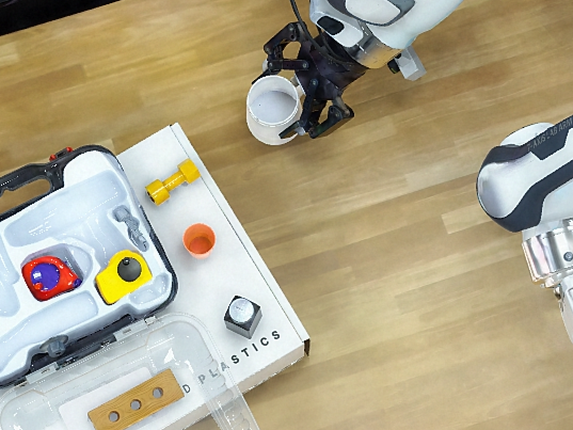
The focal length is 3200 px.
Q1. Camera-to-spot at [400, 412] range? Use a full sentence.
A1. The range from the camera to the spot at [400, 412] is 4.04 m.

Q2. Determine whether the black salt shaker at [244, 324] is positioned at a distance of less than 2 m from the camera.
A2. No

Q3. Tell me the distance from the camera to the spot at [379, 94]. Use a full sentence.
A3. The spot at [379, 94] sits 4.13 m from the camera.

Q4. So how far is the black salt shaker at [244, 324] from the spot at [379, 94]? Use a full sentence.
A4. The direct distance between the black salt shaker at [244, 324] and the spot at [379, 94] works out to 0.41 m.

